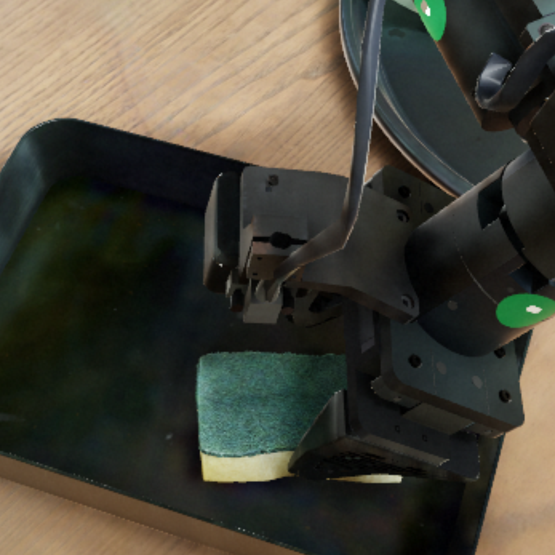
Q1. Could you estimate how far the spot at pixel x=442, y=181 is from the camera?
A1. 62.7 centimeters

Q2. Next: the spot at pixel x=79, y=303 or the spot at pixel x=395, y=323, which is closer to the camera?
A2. the spot at pixel x=395, y=323

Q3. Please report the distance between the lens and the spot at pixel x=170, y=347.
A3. 58.6 centimeters

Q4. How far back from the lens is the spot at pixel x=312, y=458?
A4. 50.7 centimeters

